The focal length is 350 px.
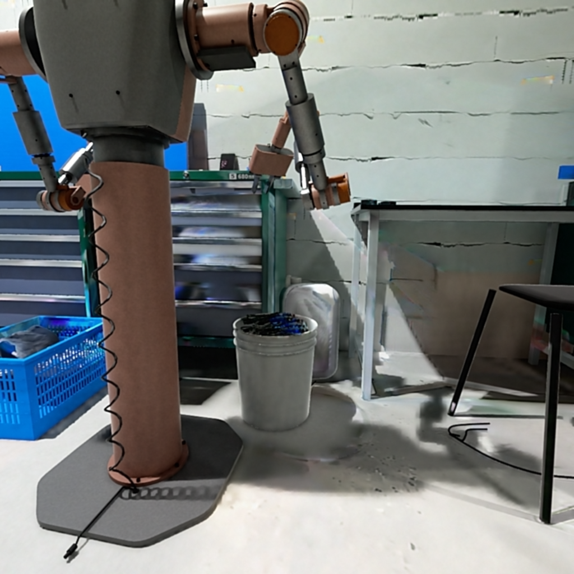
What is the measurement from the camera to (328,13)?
1630 millimetres

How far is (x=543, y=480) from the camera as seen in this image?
0.812 m

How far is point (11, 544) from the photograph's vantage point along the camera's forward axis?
739mm

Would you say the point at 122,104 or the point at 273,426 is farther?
the point at 273,426

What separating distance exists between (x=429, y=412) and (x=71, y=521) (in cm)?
113.2

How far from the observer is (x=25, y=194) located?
4.752ft

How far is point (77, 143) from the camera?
172.8 cm

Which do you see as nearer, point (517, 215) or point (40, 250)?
point (517, 215)

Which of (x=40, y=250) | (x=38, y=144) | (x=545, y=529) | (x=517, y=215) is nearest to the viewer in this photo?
(x=545, y=529)

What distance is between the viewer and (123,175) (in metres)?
0.762

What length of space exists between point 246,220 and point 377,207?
20.13 inches

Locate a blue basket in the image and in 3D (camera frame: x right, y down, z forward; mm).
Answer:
[33, 419], at (-790, 414, 1083)

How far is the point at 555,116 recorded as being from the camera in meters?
1.615

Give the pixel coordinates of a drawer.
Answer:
(235, 225)

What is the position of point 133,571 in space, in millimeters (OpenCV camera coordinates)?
(-303, 562, 685)

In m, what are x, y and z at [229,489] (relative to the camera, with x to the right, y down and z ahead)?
(-0.149, 0.525, 0.901)

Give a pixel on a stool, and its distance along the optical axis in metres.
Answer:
(549, 428), 0.806 metres

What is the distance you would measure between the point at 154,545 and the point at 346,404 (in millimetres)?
787

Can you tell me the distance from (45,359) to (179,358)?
2.291 ft

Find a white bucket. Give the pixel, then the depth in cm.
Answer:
(264, 373), 111.1 cm

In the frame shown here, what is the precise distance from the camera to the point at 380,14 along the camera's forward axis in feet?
5.285
